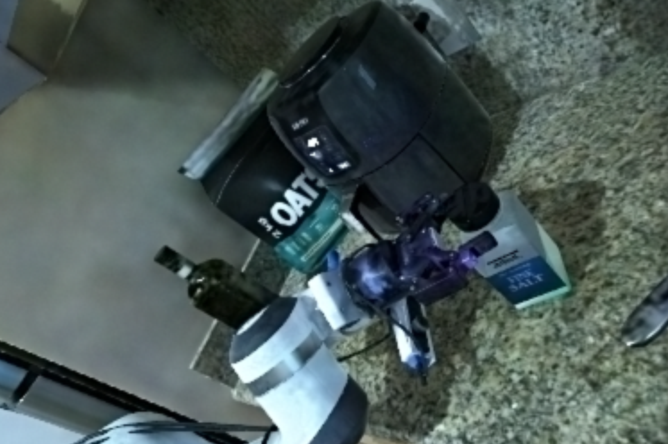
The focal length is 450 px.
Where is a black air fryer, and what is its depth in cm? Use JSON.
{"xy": [334, 120], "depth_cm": 64.6}
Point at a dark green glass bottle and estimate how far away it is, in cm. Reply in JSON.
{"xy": [217, 287], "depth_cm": 73.7}
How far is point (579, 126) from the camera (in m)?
0.699
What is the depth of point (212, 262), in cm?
76.7
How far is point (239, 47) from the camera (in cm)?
95.1
